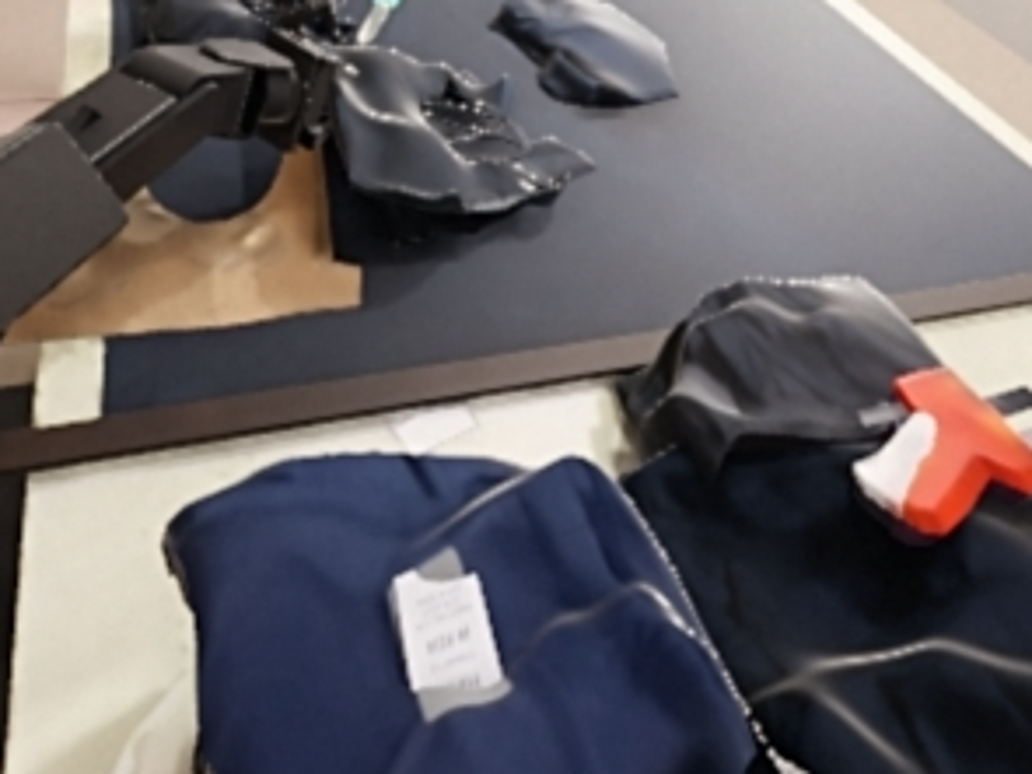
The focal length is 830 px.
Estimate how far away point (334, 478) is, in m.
0.45
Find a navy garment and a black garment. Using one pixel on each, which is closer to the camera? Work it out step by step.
Navy garment: pixel (509, 691), depth ≈ 36.8 cm
Black garment: pixel (834, 358), depth ≈ 66.6 cm
Comparison: 36.8 < 66.6
Closer: navy garment
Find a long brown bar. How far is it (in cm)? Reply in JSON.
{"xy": [274, 418], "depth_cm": 66.7}
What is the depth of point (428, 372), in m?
0.72
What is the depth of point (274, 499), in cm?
43.3
